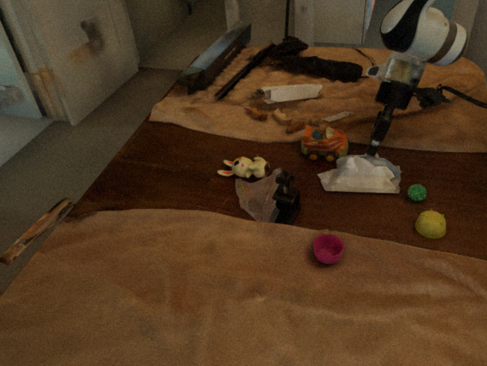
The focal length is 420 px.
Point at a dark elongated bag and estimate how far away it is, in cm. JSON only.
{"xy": [321, 65], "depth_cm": 140.2}
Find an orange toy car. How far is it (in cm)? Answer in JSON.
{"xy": [319, 142], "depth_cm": 109.2}
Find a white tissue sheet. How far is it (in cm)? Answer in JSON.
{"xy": [381, 171], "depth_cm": 101.8}
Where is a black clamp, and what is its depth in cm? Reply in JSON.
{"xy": [288, 197], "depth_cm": 91.2}
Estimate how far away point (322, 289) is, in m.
0.80
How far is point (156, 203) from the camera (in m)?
1.05
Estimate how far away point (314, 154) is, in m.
1.09
